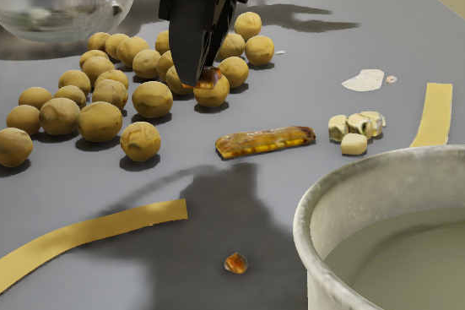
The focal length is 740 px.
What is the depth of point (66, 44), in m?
0.90
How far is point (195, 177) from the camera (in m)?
0.58
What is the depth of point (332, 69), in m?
0.80
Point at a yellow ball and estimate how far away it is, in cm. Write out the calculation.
Position in the image: (19, 143)
Opposite edges: (0, 162), (21, 130)
Size in pixels = sqrt((21 - 0)**2 + (162 - 130)**2) = 38 px
Actual size ~ 3.0 cm
Depth = focal length * actual size / size in pixels = 740 * 3.0 / 38 = 58.4 cm
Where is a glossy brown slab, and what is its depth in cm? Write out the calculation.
Position in the image: (232, 140)
Opposite edges: (216, 148), (313, 130)
Size in pixels = sqrt((313 - 216)**2 + (148 - 130)**2) = 99 px
Actual size ~ 8.5 cm
Depth = focal length * actual size / size in pixels = 740 * 8.5 / 99 = 63.5 cm
